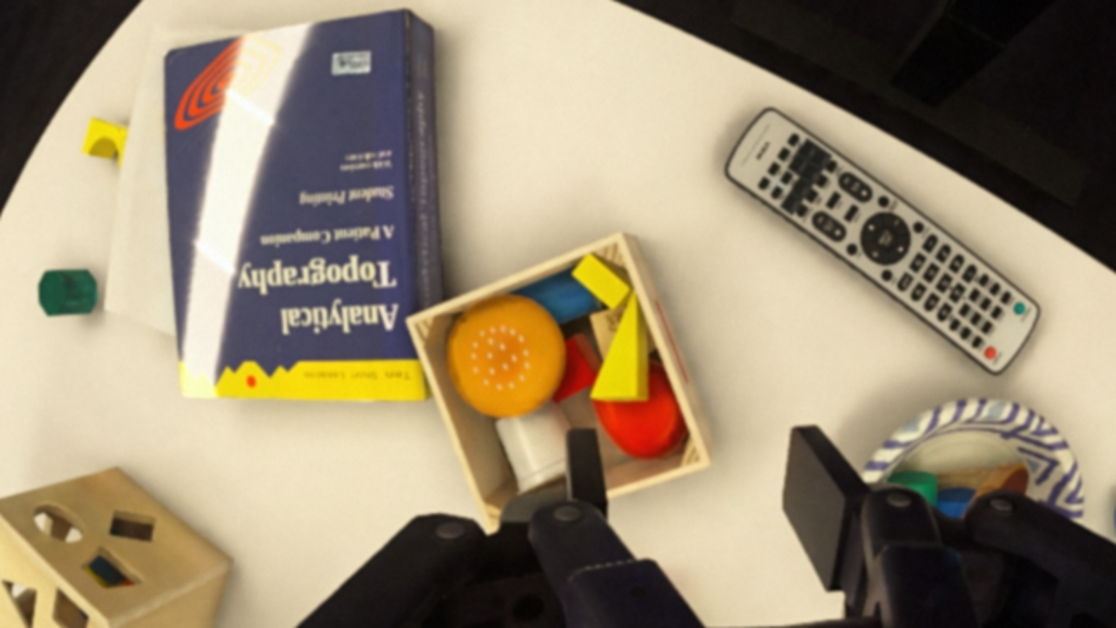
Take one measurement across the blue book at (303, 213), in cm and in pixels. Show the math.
Real size ~ 23.9 cm
Edge pixels: (296, 26), (311, 400)
Size in pixels = sqrt((311 - 296)**2 + (400 - 26)**2) = 374 px
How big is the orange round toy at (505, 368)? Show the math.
Real size ~ 6.9 cm
Edge pixels: (505, 294), (505, 417)
Size in pixels = 417 - 294 = 123 px
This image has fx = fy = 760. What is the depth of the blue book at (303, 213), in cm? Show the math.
Depth = focal length * real size / size in pixels = 760 * 23.9 / 374 = 48.6 cm
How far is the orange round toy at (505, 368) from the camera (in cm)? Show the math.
Depth = focal length * real size / size in pixels = 760 * 6.9 / 123 = 42.6 cm
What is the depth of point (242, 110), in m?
0.466
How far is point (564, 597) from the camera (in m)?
0.099
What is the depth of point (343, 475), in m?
0.503
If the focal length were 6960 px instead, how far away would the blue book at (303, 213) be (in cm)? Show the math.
Depth = focal length * real size / size in pixels = 6960 * 23.9 / 374 = 444.8 cm
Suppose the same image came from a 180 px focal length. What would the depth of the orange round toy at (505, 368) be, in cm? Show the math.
Depth = focal length * real size / size in pixels = 180 * 6.9 / 123 = 10.1 cm
